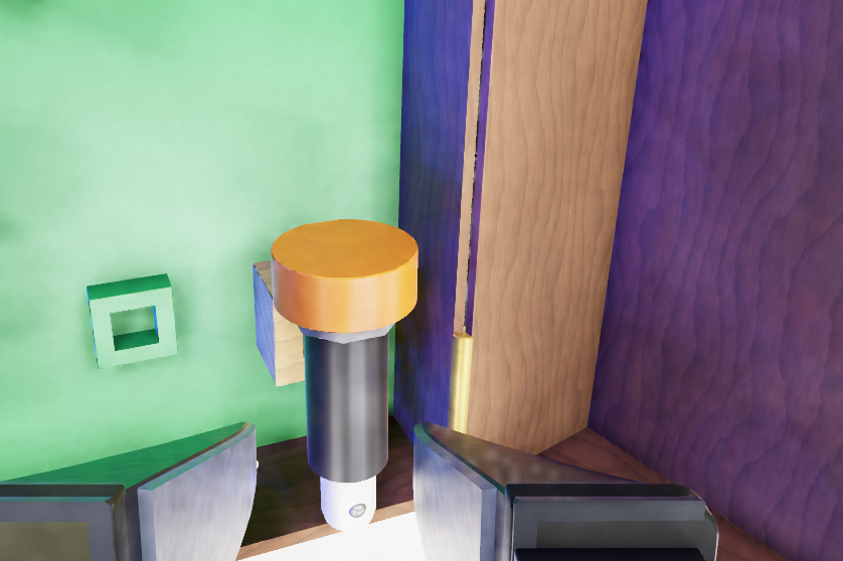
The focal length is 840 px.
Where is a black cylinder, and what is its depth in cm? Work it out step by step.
Location: (332, 367)
Edges: (306, 428), (388, 425)
Span in the image = √((388 - 306)² + (428 - 425)²) = 82 px
Real span ≈ 1.9 cm
Depth = focal length · real span / span in the image = 840 · 1.9 / 82 = 19.5 cm
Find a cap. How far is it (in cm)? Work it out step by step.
Location: (377, 278)
Edges: (271, 275), (417, 275)
Span in the image = 417 - 271 = 146 px
Real span ≈ 3.2 cm
Depth = focal length · real span / span in the image = 840 · 3.2 / 146 = 18.4 cm
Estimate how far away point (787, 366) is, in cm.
19.9
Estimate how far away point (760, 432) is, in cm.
20.9
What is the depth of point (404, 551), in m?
0.297
